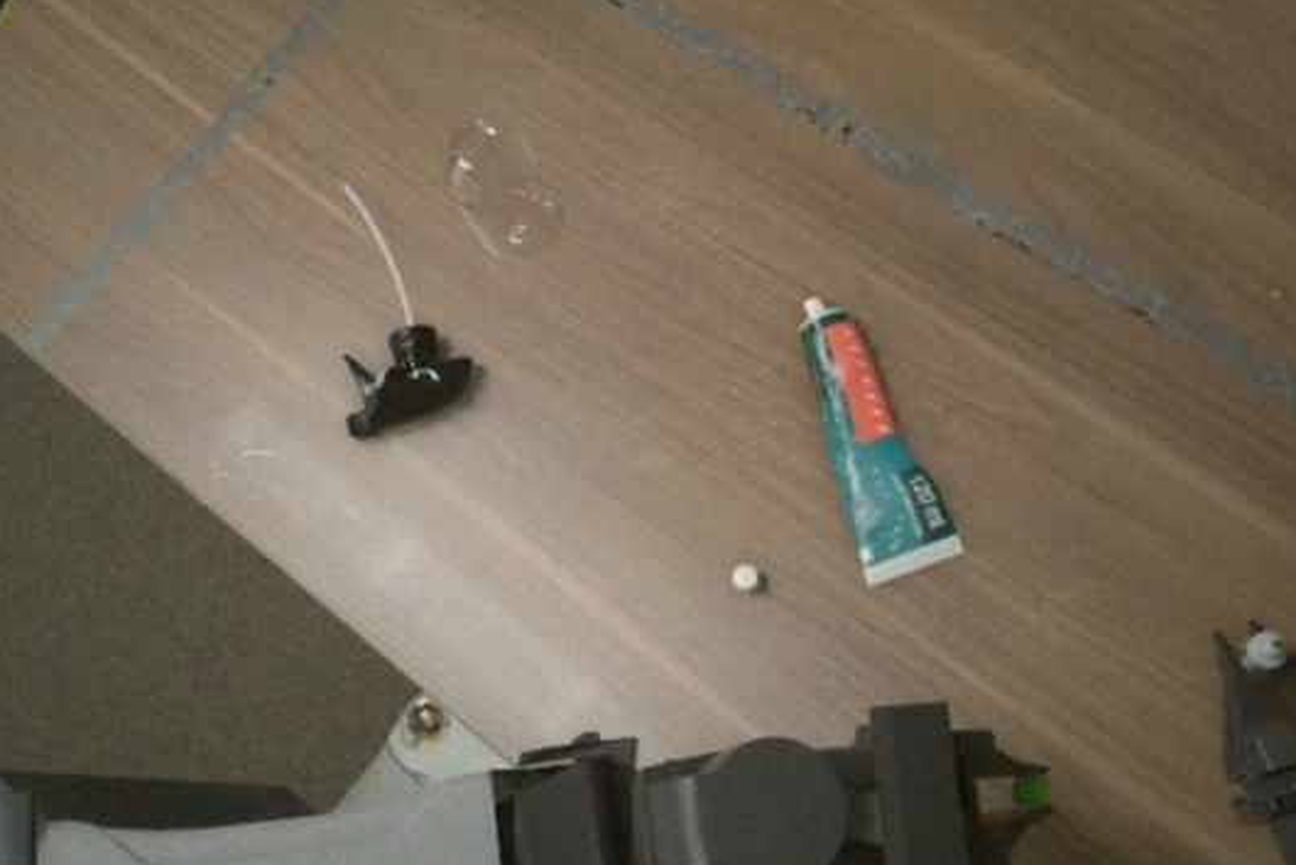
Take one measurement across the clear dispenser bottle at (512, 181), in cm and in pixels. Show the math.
Physical size ≈ 5.9 cm
Edge pixels: (463, 214), (541, 162)
Size in pixels = √((541 − 463)² + (214 − 162)²) = 94 px
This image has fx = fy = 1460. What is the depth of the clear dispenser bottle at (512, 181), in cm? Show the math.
Distance = focal length × physical size / size in pixels = 1460 × 5.9 / 94 = 91.6 cm
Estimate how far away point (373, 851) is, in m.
0.592
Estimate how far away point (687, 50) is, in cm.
102.4
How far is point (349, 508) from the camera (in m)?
0.968
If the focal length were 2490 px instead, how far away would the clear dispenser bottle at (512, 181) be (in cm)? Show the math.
Distance = focal length × physical size / size in pixels = 2490 × 5.9 / 94 = 156.3 cm
